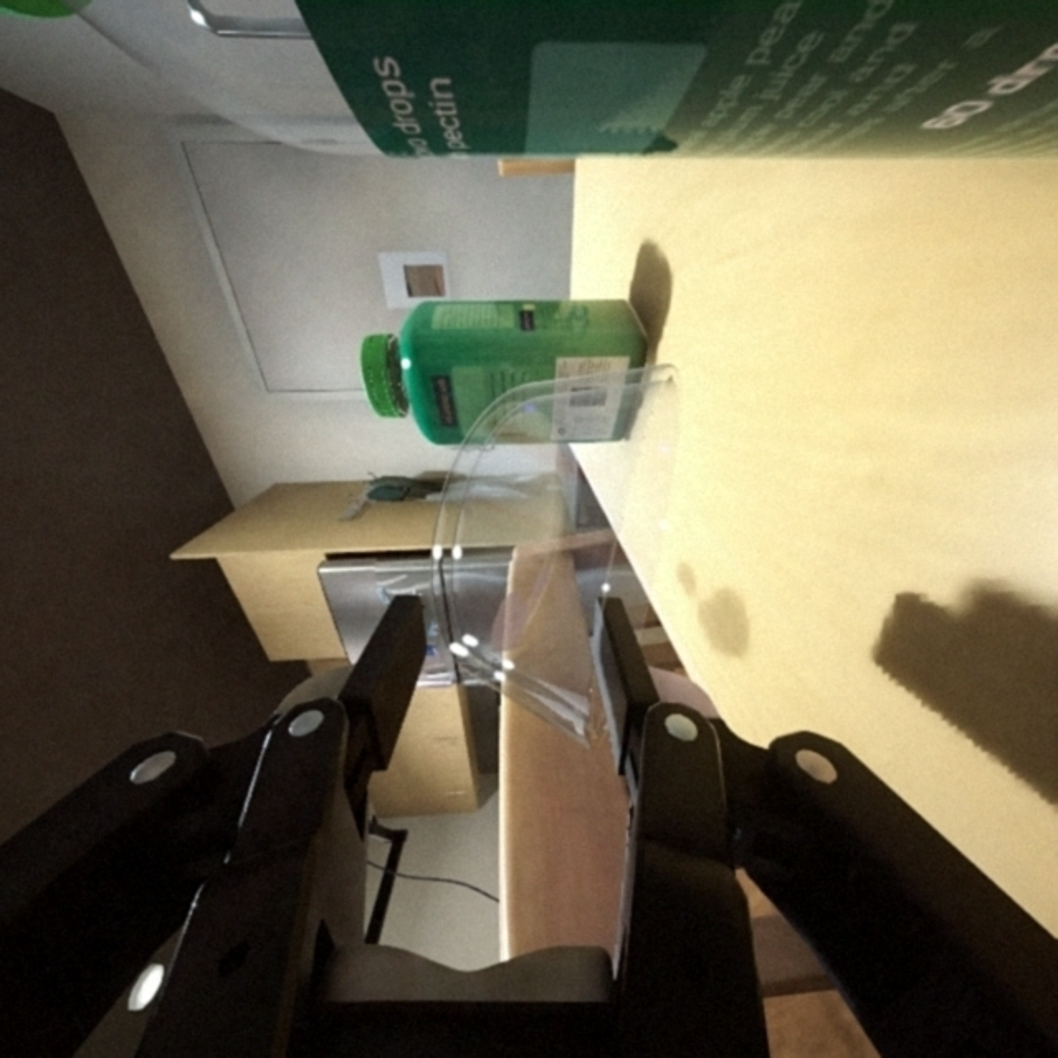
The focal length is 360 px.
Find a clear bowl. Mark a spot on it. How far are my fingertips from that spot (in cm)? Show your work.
Where the fingertips would meet: pixel (508, 620), depth ≈ 11.1 cm
Clear bowl: pixel (567, 478), depth ≈ 9.6 cm
Ahead = object depth - fingertip depth = 9.6 - 11.1 = -1.5 cm
Right of the fingertips ≈ 1.6 cm
Down from the fingertips ≈ -4.1 cm
Straight-line distance = √(ahead² + right² + down²) = √((-1.5)² + 1.6² + (-4.1)²) = 4.6 cm
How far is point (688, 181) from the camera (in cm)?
18.0
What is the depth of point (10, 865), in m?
0.045
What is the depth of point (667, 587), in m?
0.224
